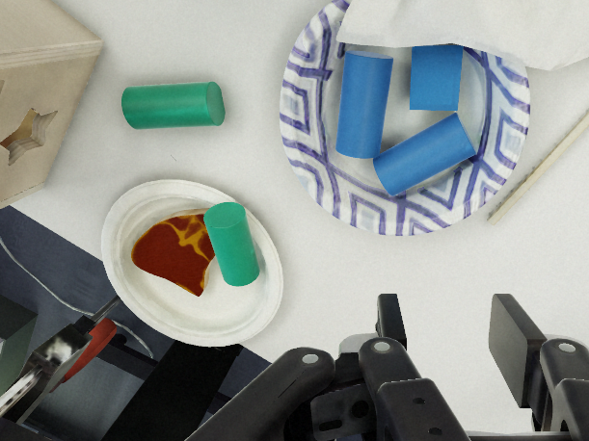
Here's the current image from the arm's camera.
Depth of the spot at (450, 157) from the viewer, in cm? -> 28.6 cm.
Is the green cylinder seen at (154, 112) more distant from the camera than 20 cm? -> Yes.
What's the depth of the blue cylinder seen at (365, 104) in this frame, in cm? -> 28.6 cm.
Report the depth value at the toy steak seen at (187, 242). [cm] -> 38.1 cm.
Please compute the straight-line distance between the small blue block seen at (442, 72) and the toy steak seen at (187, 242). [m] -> 0.225 m.
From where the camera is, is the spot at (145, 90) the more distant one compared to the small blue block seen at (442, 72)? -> Yes.
